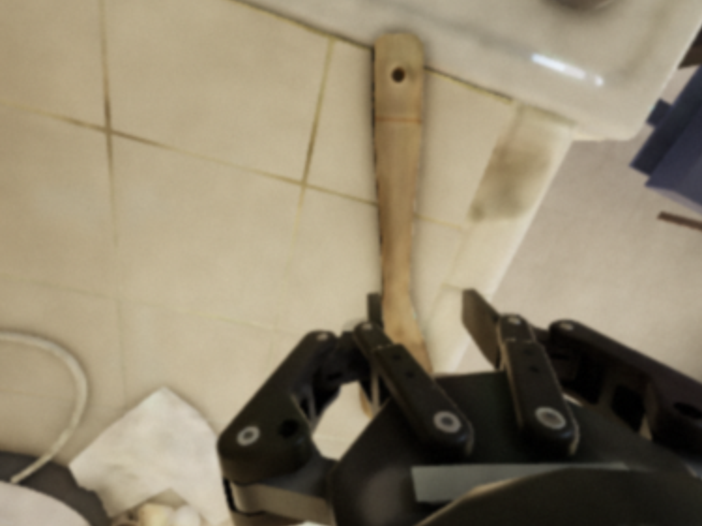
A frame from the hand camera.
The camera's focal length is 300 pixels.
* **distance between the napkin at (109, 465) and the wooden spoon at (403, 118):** 38.4 centimetres
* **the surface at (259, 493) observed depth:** 7.4 centimetres
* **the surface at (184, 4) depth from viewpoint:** 15.3 centimetres
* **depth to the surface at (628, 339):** 134.6 centimetres
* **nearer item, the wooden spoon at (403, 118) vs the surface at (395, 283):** The wooden spoon at (403, 118)
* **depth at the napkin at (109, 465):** 28.6 centimetres
